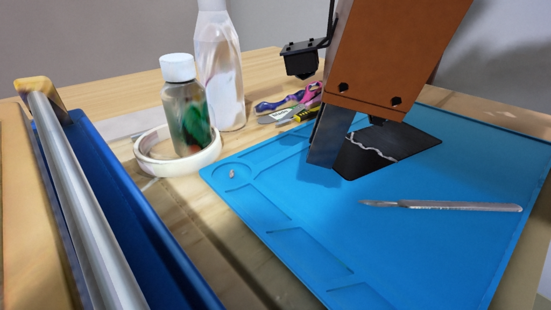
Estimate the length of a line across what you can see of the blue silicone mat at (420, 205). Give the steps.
True size: about 29.4 cm
Opposite edges: (227, 205), (533, 205)
Size in pixels = 533 - 227 = 306 px
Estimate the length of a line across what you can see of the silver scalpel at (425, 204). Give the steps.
True size: about 15.3 cm
Opposite edges: (357, 202), (521, 207)
Size in pixels = sqrt((521 - 357)^2 + (207 - 202)^2) = 164 px
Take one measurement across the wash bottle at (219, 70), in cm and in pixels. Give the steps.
True size: about 15.5 cm
Opposite edges: (212, 3), (226, 131)
Size in pixels = sqrt((226 - 212)^2 + (131 - 3)^2) = 129 px
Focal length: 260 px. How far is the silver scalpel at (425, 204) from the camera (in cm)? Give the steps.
Depth = focal length * true size / size in pixels = 260 * 15.3 / 164 = 24.3 cm
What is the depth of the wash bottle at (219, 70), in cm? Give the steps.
Depth = focal length * true size / size in pixels = 260 * 15.5 / 129 = 31.2 cm
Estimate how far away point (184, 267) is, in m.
0.093
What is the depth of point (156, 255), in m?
0.096
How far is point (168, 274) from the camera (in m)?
0.090
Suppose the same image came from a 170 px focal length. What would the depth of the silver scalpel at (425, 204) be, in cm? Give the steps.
Depth = focal length * true size / size in pixels = 170 * 15.3 / 164 = 15.9 cm
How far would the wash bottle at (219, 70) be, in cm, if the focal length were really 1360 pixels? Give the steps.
Depth = focal length * true size / size in pixels = 1360 * 15.5 / 129 = 163.4 cm
